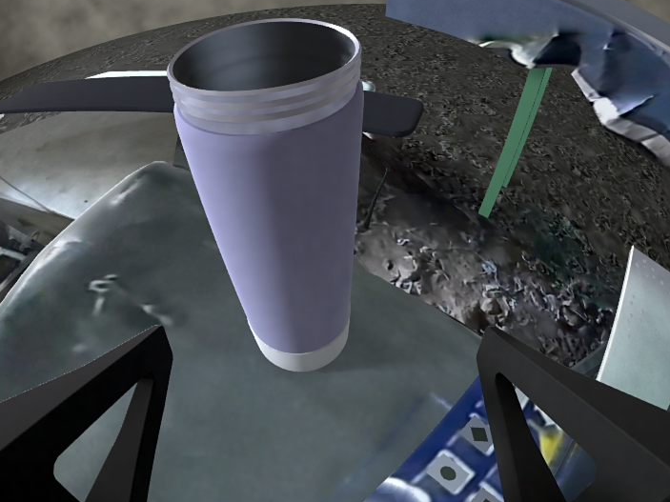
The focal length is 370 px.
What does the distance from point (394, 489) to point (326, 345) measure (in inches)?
4.16

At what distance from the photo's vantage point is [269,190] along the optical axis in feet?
0.38

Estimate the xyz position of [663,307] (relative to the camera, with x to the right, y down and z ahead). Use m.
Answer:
(0.537, 0.095, 0.441)

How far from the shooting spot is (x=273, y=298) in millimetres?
169

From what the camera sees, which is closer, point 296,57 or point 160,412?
point 160,412

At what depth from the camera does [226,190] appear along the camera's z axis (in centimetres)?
11.7

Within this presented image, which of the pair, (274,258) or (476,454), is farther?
(476,454)

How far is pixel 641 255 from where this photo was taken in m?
0.50

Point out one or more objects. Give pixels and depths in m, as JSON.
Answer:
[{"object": "lavender water bottle", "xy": [236, 107], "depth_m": 0.092}]

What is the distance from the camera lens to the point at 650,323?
42.6cm

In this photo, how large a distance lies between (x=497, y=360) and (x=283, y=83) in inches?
5.35

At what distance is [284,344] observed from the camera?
213 millimetres

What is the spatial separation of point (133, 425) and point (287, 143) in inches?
3.61

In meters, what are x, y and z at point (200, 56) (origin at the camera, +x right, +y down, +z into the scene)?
(-0.051, -0.073, 0.121)

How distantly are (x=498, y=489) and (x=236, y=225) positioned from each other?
0.23 metres

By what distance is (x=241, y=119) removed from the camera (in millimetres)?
96

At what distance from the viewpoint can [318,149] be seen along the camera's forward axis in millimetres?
109

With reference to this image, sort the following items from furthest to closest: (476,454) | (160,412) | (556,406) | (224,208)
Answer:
(476,454) > (224,208) > (160,412) > (556,406)
